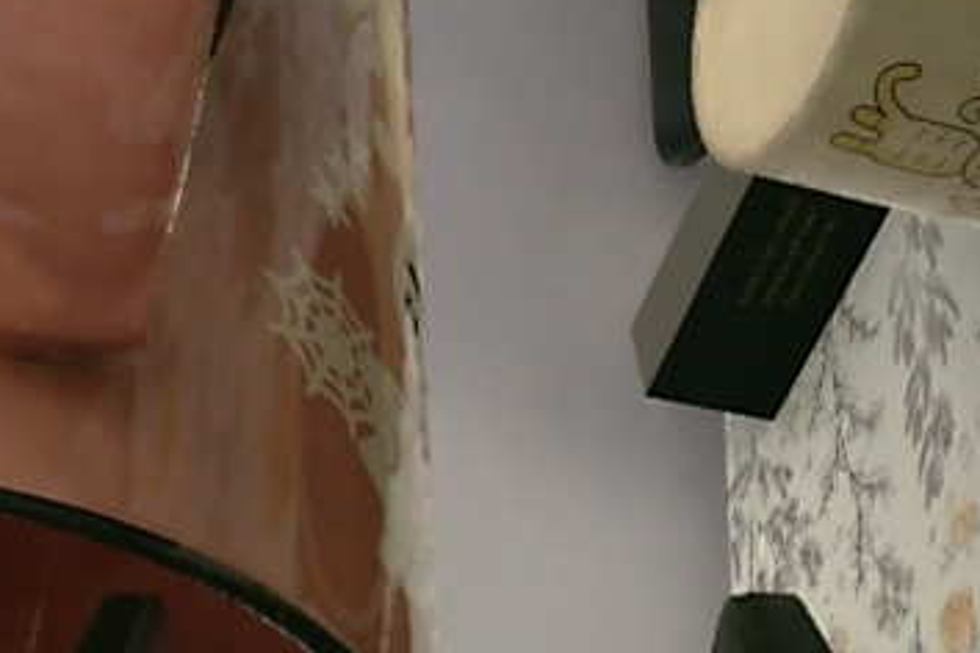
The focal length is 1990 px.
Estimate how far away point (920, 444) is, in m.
0.584
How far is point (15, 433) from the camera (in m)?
0.125
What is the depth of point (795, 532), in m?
0.654
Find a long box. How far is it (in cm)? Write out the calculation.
Location: (754, 305)
Edge pixels: (665, 253), (824, 328)
Apparent size = √((824 - 665)² + (328 - 253)²) = 176 px
Real size ≈ 5.9 cm
Distance from the camera = focal length × real size / apparent size = 1990 × 5.9 / 176 = 66.7 cm
